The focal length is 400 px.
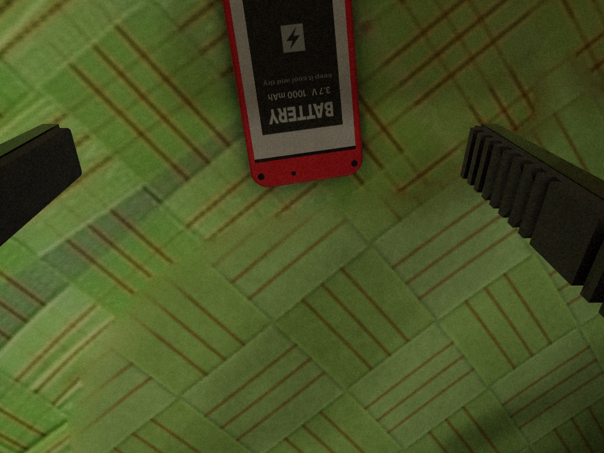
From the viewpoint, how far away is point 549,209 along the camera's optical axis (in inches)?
2.61

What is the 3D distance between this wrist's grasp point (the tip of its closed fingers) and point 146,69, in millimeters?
90

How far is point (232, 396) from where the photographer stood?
0.208m

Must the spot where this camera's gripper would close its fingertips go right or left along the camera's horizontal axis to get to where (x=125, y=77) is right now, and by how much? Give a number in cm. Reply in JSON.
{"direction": "left", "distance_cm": 6.1}

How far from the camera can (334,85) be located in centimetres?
15.3

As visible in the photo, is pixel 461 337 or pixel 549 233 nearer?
pixel 549 233

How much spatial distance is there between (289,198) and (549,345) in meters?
0.169

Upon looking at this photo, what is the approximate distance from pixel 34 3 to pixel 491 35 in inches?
6.88

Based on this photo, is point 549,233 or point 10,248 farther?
point 10,248

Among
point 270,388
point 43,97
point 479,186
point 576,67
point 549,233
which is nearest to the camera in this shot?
point 549,233

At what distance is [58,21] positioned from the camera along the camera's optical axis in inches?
5.76

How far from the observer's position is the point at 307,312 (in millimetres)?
198

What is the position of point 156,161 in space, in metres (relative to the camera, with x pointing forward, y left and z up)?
(0.166, 0.060, 0.027)

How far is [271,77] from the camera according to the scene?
0.149 metres

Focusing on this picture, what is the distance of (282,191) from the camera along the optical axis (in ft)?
0.580

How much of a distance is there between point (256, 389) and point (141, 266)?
87 millimetres

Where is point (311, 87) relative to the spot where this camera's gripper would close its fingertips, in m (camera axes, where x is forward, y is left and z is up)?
(0.056, -0.010, 0.034)

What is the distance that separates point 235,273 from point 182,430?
9.3 centimetres

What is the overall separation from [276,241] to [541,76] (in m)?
0.136

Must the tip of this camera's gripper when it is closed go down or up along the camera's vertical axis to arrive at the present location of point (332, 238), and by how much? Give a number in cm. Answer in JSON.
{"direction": "down", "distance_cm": 2.3}

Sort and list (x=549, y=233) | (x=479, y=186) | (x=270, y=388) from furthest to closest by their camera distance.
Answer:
1. (x=270, y=388)
2. (x=479, y=186)
3. (x=549, y=233)

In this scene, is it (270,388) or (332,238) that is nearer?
(332,238)

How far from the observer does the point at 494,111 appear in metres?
0.177

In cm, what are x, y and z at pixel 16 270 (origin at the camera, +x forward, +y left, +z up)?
(17.3, 12.2, -1.9)

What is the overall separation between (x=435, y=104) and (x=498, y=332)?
12.6 cm

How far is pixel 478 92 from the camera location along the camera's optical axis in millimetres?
174

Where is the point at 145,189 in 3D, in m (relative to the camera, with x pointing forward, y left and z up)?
(0.169, 0.065, 0.015)
